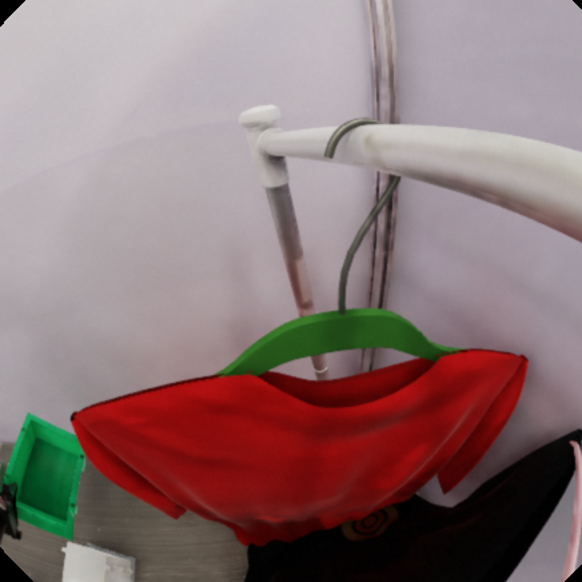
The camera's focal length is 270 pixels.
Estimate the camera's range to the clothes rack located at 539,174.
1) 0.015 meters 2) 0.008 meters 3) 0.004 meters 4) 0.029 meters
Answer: 4
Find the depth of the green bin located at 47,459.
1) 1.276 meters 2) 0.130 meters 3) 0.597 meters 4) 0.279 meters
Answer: 4
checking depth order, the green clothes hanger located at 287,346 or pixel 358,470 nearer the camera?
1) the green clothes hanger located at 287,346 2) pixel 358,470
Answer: 1
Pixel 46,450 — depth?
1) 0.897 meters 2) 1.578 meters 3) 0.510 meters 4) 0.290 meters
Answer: 4
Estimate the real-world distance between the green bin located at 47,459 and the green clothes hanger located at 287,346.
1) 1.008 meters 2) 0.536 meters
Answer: 2
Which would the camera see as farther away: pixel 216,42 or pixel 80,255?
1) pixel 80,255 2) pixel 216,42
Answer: 1
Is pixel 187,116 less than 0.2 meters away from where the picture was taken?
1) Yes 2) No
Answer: 2
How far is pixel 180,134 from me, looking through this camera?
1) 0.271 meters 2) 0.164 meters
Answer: 1
